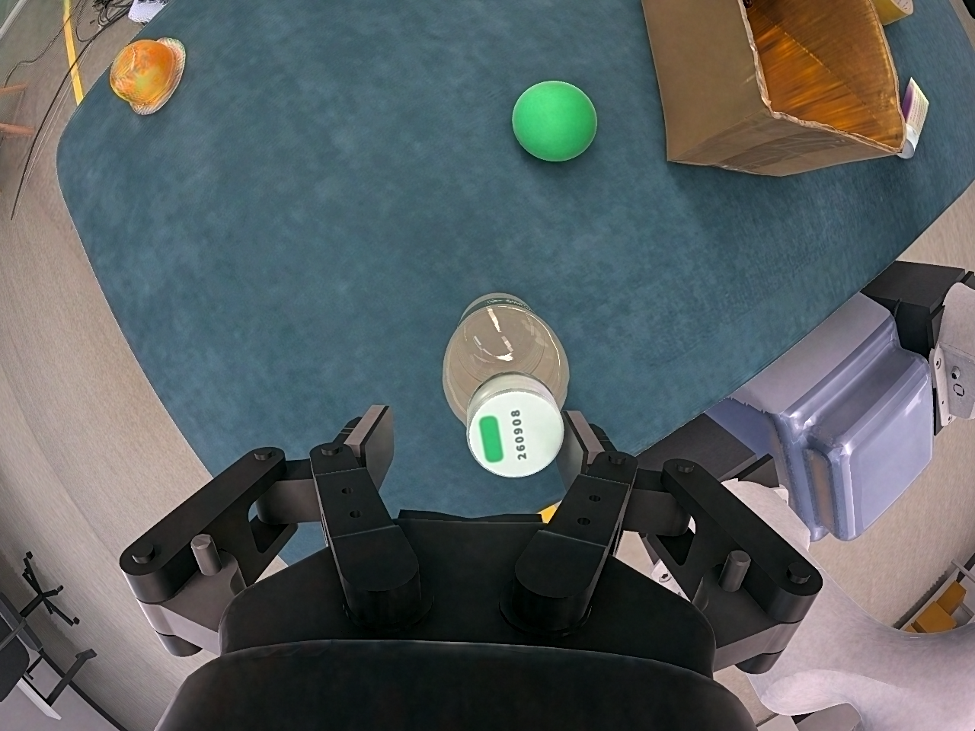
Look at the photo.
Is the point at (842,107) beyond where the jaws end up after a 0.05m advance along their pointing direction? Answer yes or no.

yes

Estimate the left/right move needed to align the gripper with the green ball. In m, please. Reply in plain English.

0.053m to the right or so.

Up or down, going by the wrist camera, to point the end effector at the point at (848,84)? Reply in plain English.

Direction: up.

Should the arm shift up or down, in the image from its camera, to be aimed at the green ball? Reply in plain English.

Up.

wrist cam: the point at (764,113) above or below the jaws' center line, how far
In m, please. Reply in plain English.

0.155m up in the wrist view.

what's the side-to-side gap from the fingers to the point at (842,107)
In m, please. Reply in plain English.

Best guess: 0.279m to the right.

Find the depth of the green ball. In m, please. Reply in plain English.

Somewhere near 0.254m.

